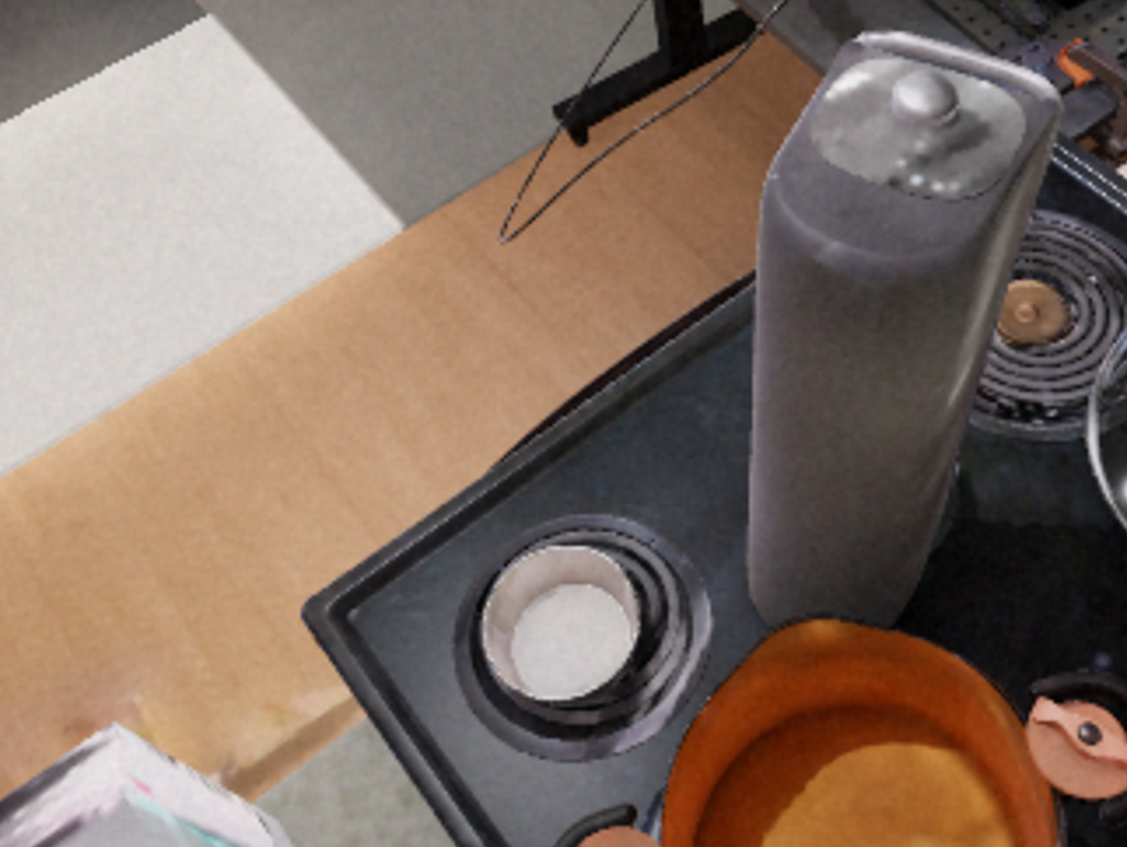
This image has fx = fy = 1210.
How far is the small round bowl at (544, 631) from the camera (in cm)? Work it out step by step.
Actual span ≈ 10.7 cm
Edges: (483, 626), (637, 626)
Apparent span = 637 - 483 = 154 px
Depth = focal length * actual span / apparent span = 1210 * 10.7 / 154 = 84.1 cm
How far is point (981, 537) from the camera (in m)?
0.902
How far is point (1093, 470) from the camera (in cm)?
89.7
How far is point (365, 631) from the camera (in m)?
0.887
